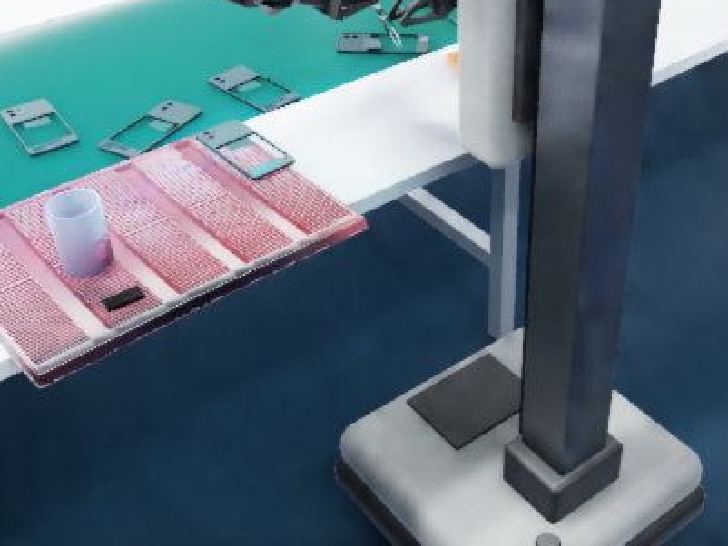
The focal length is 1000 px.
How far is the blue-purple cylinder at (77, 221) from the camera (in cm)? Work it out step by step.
Real size: about 10.8 cm
Edges: (67, 190), (94, 275)
Size in the image = sqrt((94 - 67)^2 + (275 - 190)^2) = 89 px
Distance from the camera = focal length * real size / size in the image = 1000 * 10.8 / 89 = 121.3 cm
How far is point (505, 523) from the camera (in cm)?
160.1
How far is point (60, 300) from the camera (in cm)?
119.5
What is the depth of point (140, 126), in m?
1.549
